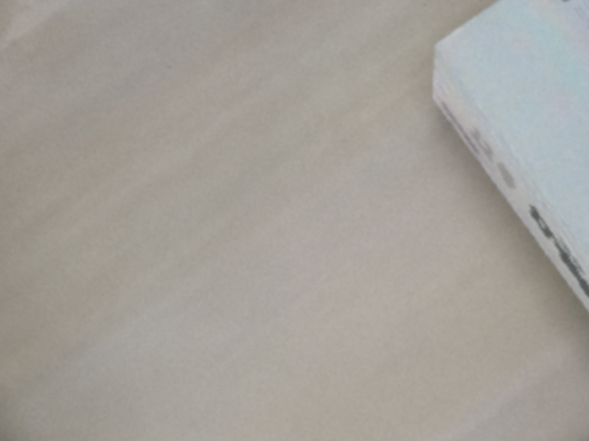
**How far is the spot at pixel (269,115) from me, looking through this camera? Answer in a sentence.**
The z-distance from the camera to the spot at pixel (269,115) is 87.9 cm.

**I'd like the distance from the camera to the spot at pixel (91,393). Answer in a sentence.**
Seen from the camera, the spot at pixel (91,393) lies at a depth of 85.7 cm.

**What's the depth of the spot at pixel (219,63) in this frame? Answer in a sentence.**
The distance from the camera to the spot at pixel (219,63) is 88.5 cm.

**What's the depth of the spot at pixel (413,1) in this frame? Answer in a sentence.**
The camera sees the spot at pixel (413,1) at a depth of 88.7 cm.

**Can you tell how far the spot at pixel (299,217) is from the camera? Answer in a sentence.**
The spot at pixel (299,217) sits 86.9 cm from the camera.

**Estimate how far from the lens the spot at pixel (303,361) is. Answer in a sentence.**
The estimated depth of the spot at pixel (303,361) from the camera is 85.6 cm.

**distance camera the spot at pixel (299,161)
Answer in a sentence.**
The spot at pixel (299,161) is at a depth of 87.4 cm.

